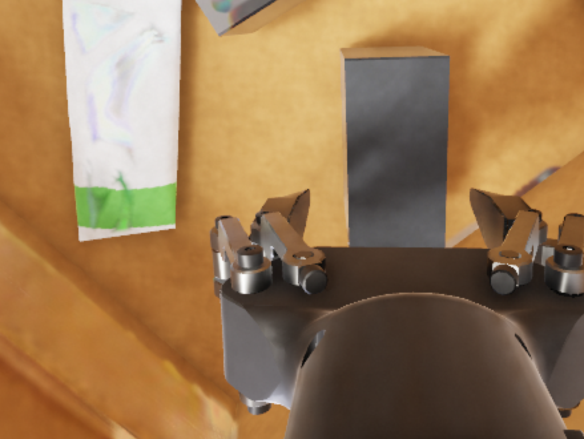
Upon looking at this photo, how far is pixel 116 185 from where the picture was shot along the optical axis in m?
0.282

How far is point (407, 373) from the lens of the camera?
7.6 cm

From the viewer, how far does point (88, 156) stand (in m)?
0.276

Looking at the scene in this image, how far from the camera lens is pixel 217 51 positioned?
27.5cm

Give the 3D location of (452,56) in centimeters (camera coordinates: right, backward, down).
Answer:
(9.4, -26.6, -9.5)

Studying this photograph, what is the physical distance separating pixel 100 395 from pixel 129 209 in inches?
3.77

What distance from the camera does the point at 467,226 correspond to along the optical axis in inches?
12.11

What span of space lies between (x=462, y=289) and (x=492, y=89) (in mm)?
193

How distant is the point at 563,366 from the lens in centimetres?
10.9

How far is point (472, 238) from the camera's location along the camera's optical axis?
0.304m

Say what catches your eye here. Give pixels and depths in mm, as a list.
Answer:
- small black box [394, 181]: 225 mm

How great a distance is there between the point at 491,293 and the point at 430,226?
0.117 meters

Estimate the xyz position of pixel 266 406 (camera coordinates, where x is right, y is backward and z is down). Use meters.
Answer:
(-0.005, -0.140, 0.046)

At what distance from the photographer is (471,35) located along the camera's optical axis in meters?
0.260

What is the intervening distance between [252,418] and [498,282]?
10.23 inches
